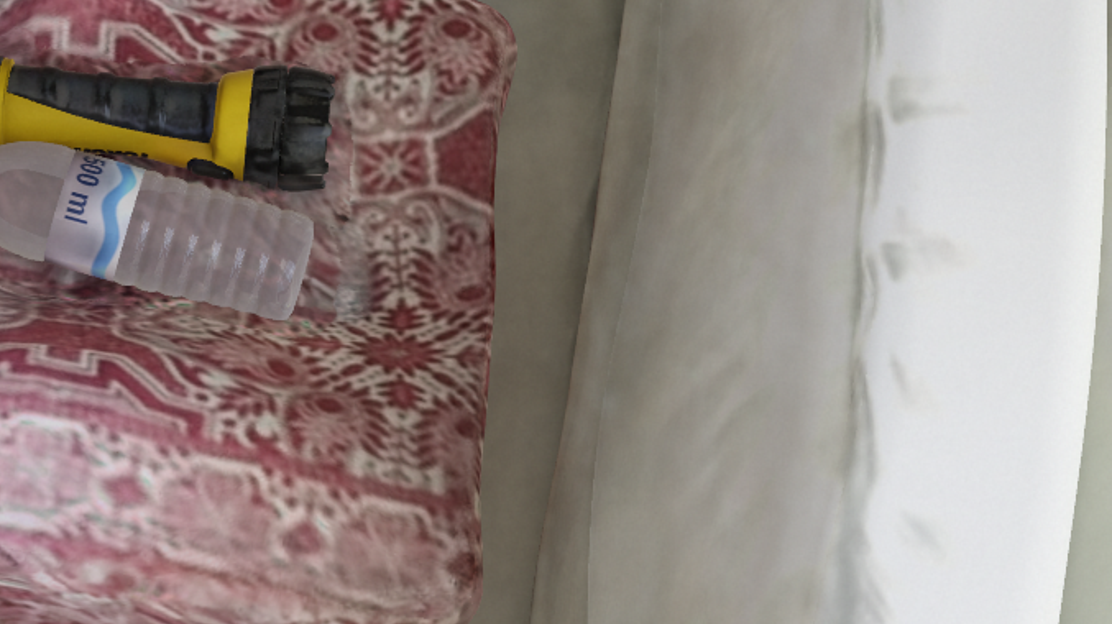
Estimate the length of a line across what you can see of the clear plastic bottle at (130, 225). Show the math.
Real size ≈ 5.9 cm
Opposite edges: (115, 282), (146, 171)
Size in pixels = sqrt((146 - 115)^2 + (282 - 171)^2) = 115 px
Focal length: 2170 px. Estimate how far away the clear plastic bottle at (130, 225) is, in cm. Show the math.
Distance = focal length * real size / size in pixels = 2170 * 5.9 / 115 = 111.3 cm
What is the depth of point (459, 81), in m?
1.208
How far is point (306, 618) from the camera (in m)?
1.043
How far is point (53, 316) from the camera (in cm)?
108.6
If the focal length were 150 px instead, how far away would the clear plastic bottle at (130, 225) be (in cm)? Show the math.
Distance = focal length * real size / size in pixels = 150 * 5.9 / 115 = 7.7 cm
